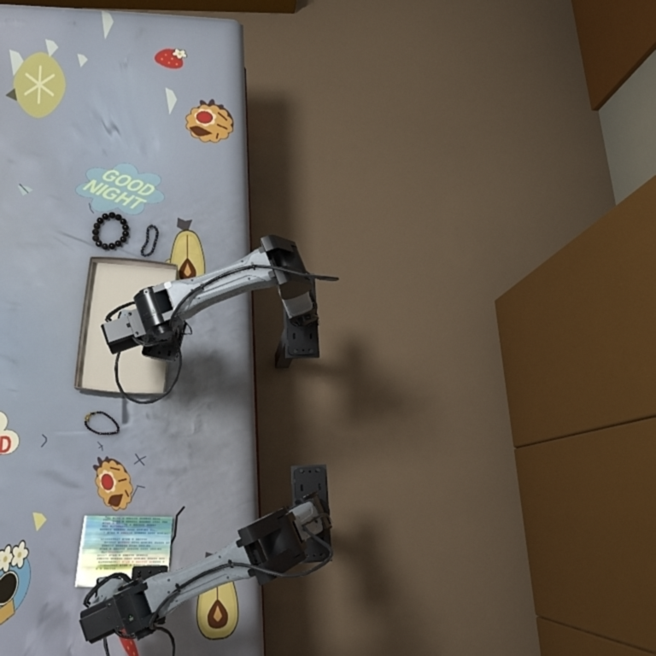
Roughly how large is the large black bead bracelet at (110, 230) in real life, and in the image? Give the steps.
Actual size ≈ 9.1 cm
Edges: (110, 211), (110, 249)
Size in the image = 249 - 211 = 38 px
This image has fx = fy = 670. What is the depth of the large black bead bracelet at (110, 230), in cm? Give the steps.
Depth = focal length × actual size / size in the image = 670 × 9.1 / 38 = 160.4 cm
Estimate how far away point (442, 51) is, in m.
2.530
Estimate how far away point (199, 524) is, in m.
1.438
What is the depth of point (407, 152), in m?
2.390
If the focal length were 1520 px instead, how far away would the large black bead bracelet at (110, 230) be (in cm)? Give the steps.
Depth = focal length × actual size / size in the image = 1520 × 9.1 / 38 = 364.0 cm
